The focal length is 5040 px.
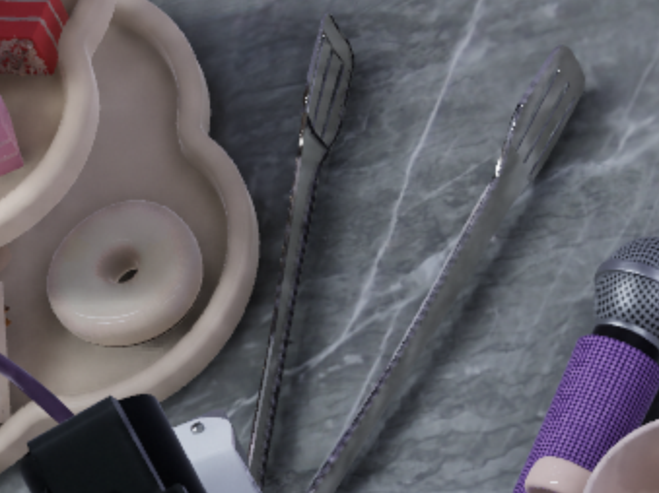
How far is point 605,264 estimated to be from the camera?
2.208 meters

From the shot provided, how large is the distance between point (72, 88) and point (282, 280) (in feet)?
0.456

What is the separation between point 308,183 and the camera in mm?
2324

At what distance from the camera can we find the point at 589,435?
2171 mm

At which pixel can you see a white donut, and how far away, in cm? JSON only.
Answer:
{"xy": [96, 305], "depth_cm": 230.1}

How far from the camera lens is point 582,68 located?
2325 mm

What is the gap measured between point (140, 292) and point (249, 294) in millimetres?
51

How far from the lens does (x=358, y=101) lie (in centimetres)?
235.6

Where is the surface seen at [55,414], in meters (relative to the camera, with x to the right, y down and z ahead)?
(-0.107, 0.066, 1.964)

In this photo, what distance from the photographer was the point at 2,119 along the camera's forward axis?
2212mm

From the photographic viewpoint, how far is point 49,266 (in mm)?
2357

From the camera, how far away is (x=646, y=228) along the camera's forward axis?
2.266 m

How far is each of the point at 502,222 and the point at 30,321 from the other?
228mm

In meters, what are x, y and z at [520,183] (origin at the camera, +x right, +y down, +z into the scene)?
(0.086, -0.029, 2.284)
